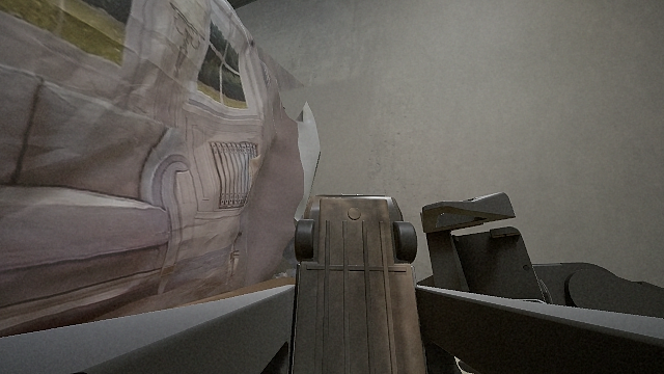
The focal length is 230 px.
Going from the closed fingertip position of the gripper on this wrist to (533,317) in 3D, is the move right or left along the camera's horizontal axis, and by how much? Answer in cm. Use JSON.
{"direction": "right", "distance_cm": 1.6}

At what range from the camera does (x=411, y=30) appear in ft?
3.17

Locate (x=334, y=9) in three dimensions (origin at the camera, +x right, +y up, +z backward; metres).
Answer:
(0.013, 0.886, -1.158)

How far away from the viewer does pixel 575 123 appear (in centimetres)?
69.1

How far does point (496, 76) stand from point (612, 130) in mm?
350

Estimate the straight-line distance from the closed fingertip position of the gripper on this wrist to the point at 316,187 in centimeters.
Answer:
93.4

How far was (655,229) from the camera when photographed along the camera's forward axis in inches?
22.98

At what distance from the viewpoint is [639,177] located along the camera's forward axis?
61.4cm

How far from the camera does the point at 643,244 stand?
58.6 cm

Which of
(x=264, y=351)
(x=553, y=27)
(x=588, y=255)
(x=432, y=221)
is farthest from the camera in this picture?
(x=553, y=27)

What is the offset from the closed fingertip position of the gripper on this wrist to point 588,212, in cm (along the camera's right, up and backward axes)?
(70.4, -3.7, -57.5)

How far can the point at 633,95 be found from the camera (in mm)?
653

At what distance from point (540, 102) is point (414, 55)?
468mm

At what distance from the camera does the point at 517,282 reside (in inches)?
6.91

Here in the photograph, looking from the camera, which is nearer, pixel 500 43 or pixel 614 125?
pixel 614 125

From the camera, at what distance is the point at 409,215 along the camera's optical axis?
2.699ft

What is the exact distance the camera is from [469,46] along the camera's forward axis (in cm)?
86.0

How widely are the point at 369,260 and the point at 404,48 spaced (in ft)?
3.69

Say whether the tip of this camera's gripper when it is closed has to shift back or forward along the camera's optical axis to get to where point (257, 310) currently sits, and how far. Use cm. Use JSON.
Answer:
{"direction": "back", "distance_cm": 3.2}

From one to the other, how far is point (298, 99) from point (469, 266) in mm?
1102

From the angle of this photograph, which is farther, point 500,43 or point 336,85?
point 336,85

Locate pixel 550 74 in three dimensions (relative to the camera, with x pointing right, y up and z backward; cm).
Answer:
(70.1, 36.1, -74.2)

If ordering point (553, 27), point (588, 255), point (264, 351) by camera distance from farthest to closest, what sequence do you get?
point (553, 27), point (588, 255), point (264, 351)

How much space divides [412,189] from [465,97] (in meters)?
0.38

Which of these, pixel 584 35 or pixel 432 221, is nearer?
pixel 432 221

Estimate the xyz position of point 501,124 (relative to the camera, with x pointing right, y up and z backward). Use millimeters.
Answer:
(563, 208, -767)

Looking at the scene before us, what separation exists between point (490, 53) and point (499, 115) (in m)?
0.24
